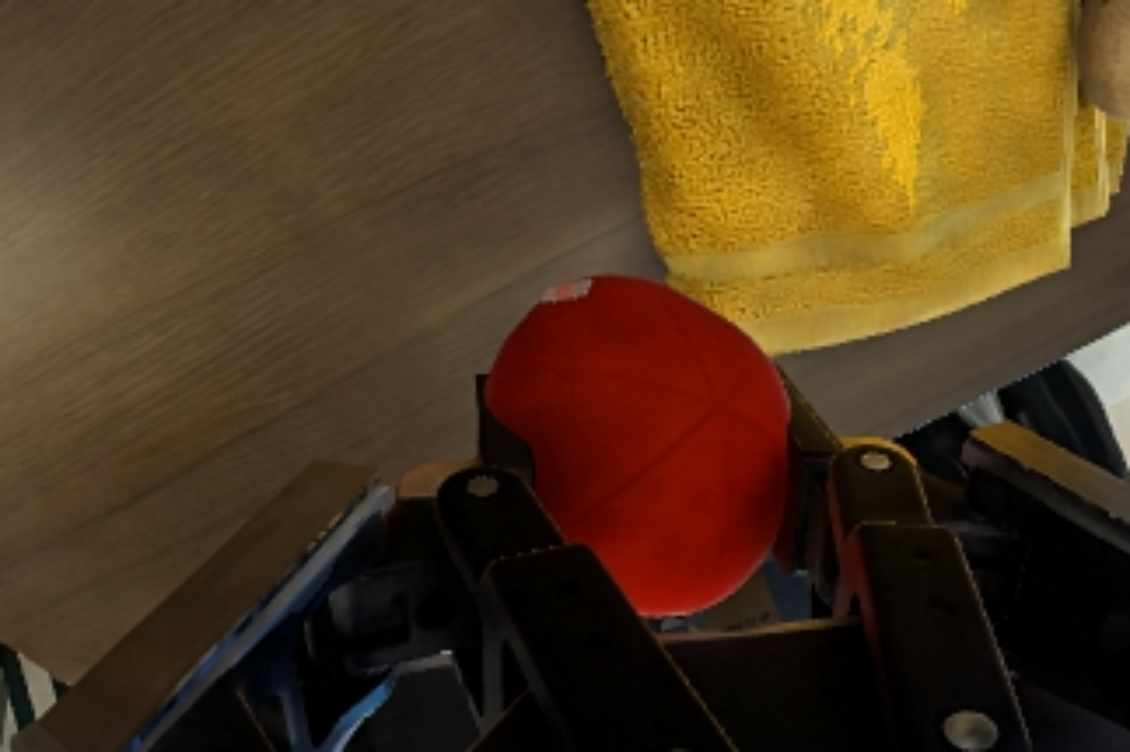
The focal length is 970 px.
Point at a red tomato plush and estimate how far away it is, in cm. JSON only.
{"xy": [652, 498], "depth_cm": 12.9}
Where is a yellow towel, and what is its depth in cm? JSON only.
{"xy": [897, 50], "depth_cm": 25.7}
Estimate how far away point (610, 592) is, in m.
0.09
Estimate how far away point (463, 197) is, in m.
0.31
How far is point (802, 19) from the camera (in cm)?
23.4
